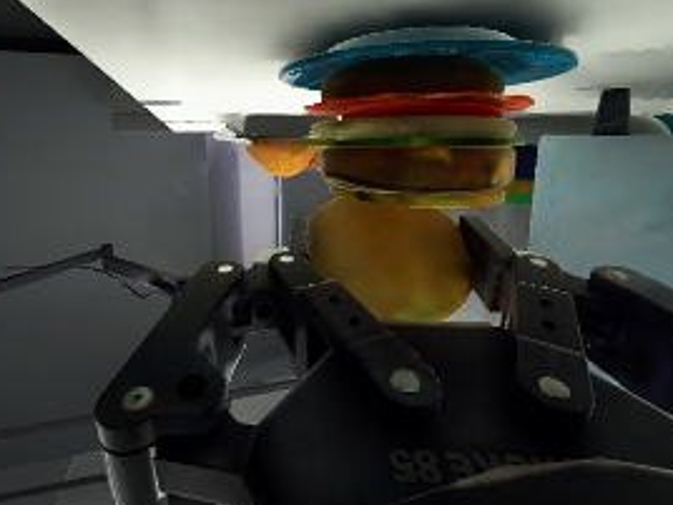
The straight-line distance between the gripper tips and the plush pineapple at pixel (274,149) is 0.298 m.
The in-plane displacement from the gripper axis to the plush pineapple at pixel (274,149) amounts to 0.072 m left and 0.030 m down.
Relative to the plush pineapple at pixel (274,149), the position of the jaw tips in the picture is lower.
